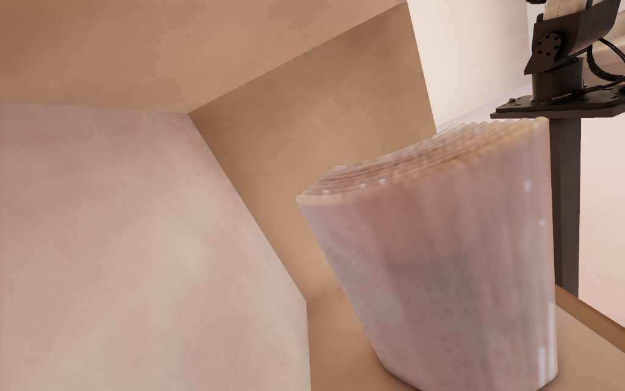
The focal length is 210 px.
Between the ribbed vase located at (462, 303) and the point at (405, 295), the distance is 3.3 centimetres.
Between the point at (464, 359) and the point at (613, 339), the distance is 14.0 centimetres.
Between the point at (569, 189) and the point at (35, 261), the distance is 75.5 centimetres.
